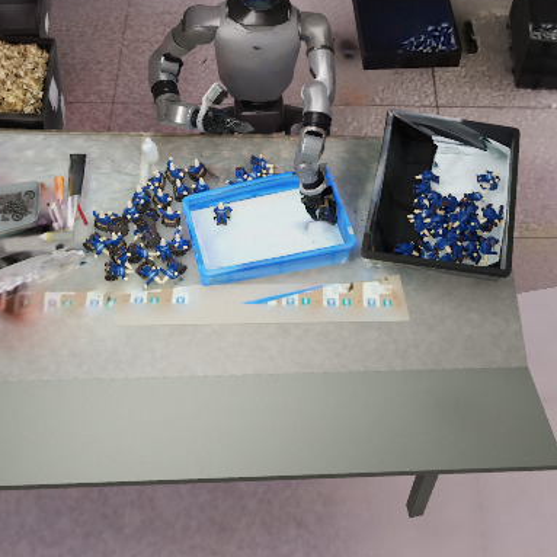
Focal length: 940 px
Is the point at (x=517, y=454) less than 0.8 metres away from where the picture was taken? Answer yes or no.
No.
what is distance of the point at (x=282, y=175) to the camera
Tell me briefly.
Depth: 2.29 metres.
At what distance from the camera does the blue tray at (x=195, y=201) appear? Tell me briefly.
2.27 metres, roughly.
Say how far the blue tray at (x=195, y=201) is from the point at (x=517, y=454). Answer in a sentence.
I get 0.94 metres.
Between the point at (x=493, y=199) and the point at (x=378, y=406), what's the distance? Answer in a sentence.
I'd say 0.64 metres.
